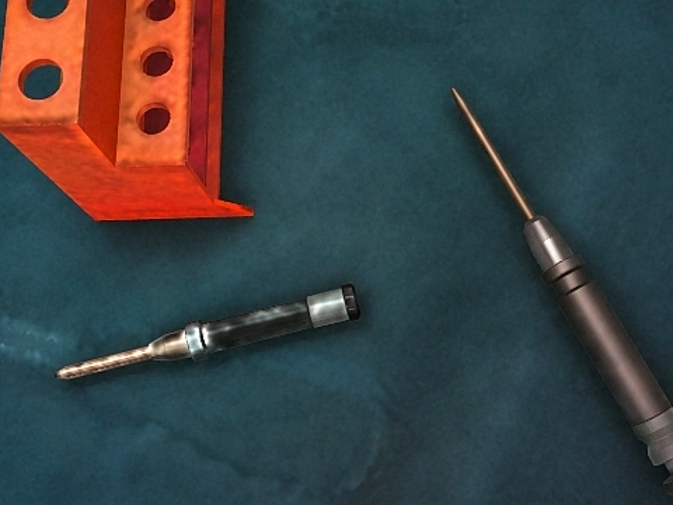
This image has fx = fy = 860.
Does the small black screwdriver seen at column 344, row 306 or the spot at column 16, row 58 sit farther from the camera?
the small black screwdriver seen at column 344, row 306

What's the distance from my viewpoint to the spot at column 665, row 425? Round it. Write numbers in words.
eleven inches

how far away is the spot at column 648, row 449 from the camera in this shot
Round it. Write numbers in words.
eleven inches

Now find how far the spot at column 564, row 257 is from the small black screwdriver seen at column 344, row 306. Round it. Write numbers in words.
three inches

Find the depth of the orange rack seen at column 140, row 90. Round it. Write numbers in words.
eleven inches

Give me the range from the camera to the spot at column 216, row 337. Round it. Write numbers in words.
twelve inches

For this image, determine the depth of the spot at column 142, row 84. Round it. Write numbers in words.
eleven inches

